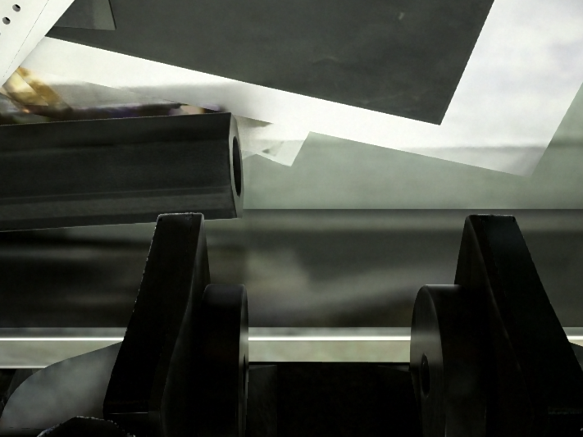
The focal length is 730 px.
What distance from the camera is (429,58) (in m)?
0.264

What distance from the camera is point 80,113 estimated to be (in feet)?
0.922

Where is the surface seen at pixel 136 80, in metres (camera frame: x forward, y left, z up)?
(0.269, 0.057, 0.051)

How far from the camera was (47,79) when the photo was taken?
0.272 metres

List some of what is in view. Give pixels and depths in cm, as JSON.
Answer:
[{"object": "black tube", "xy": [47, 193], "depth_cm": 26.0}]

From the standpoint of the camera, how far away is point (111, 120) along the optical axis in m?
0.270

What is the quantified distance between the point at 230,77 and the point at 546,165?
0.133m

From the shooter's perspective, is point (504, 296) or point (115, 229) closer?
point (504, 296)

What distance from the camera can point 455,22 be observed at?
0.840 ft

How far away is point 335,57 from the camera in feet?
0.863

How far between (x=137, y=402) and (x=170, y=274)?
21 millimetres

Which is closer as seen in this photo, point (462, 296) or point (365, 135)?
point (462, 296)

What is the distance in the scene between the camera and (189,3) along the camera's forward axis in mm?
251

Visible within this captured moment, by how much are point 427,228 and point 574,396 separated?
0.223m

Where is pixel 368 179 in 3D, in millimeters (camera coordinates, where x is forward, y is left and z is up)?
(302, -32, 16)

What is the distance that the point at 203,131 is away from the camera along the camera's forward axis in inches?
10.29

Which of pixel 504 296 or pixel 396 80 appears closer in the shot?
pixel 504 296

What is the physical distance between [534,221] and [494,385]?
22.5 centimetres
